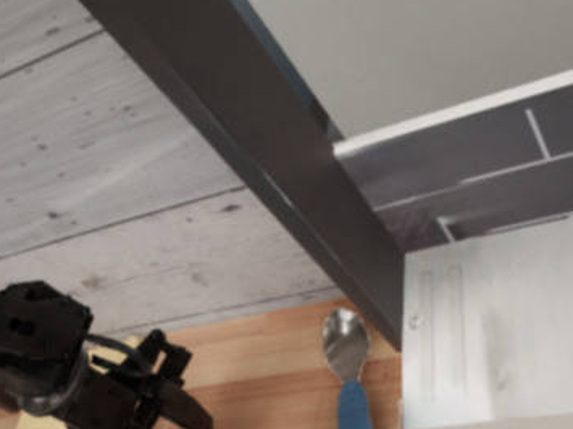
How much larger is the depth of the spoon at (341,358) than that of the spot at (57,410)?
Around 8.5cm
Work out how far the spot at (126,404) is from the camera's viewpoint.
Around 37.1cm
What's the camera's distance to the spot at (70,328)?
Around 33.9cm
